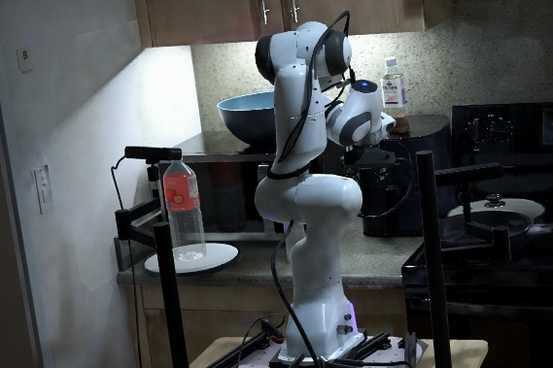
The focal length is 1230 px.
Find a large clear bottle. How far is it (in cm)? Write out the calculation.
Location: (189, 249)
Edge pixels: (168, 212), (200, 207)
Span in pixels = √((200 − 168)² + (212 − 207)²) = 32 px
Actual span ≈ 8.8 cm
Distance = focal length × actual span / span in pixels = 1230 × 8.8 / 32 = 338.2 cm
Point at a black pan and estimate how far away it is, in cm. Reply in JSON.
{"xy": [525, 223], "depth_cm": 313.0}
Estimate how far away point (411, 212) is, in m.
3.453
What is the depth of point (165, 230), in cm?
268.7
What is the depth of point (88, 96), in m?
3.321
